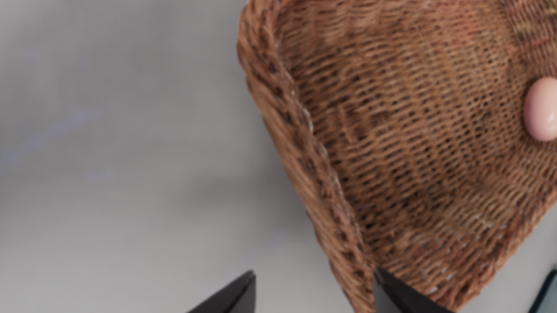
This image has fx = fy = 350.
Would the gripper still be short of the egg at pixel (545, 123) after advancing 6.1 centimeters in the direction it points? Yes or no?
Yes
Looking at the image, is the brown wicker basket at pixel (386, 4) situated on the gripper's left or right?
From what I can see, right.
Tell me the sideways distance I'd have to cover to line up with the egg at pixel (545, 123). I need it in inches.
I'd say 7.5 inches right.
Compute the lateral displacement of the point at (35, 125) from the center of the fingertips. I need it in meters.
Something like 0.151 meters left.
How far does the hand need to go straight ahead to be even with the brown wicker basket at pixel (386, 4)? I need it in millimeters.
96 millimeters from the fingertips.
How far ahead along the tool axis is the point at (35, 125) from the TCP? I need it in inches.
Estimated 1.7 inches.
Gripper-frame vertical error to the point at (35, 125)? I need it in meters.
For the arm to point straight at the point at (35, 125), its up/down shift in gripper coordinates is 0.053 meters up.
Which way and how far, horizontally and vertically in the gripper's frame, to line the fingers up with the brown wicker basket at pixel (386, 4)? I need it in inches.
It's 1.7 inches right and 4.5 inches up in the gripper's frame.
